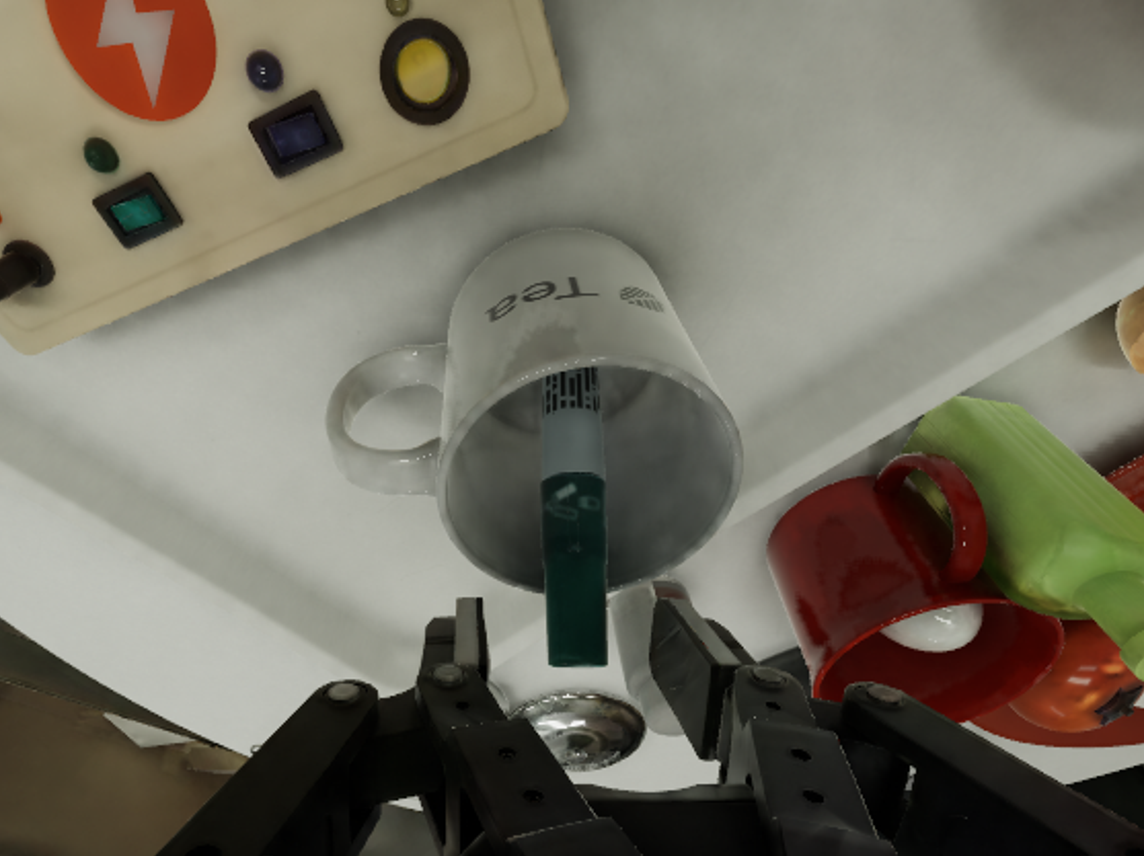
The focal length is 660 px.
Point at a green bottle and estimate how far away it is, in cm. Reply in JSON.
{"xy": [1097, 567], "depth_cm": 20.8}
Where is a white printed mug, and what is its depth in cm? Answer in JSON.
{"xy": [658, 485], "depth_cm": 21.7}
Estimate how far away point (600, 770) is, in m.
0.470
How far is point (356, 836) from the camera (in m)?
0.109
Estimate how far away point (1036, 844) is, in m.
0.088
